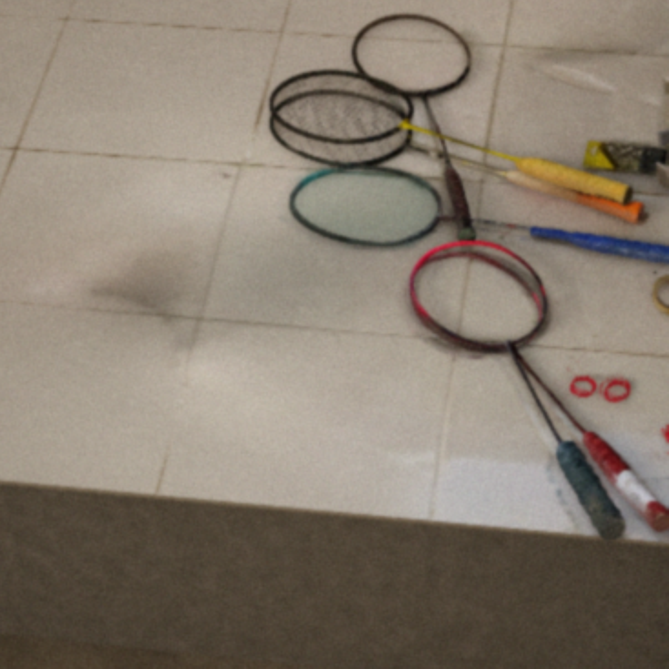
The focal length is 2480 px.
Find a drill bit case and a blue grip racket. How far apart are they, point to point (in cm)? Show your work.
Drill bit case: pixel (640, 159), depth ≈ 409.4 cm
Blue grip racket: pixel (318, 199), depth ≈ 406.7 cm
Difference in the image plane ≈ 53.8 cm
Depth difference = 409.4 - 406.7 = 2.7 cm
Distance = sqrt(difference in the image plane^2 + depth difference^2) = sqrt(53.8^2 + 2.7^2) = 53.9 cm
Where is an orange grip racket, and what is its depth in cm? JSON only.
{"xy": [609, 206], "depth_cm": 399.8}
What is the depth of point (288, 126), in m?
4.189
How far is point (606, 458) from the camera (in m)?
3.544
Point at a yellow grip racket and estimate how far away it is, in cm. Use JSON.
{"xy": [578, 177], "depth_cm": 399.5}
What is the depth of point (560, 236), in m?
3.940
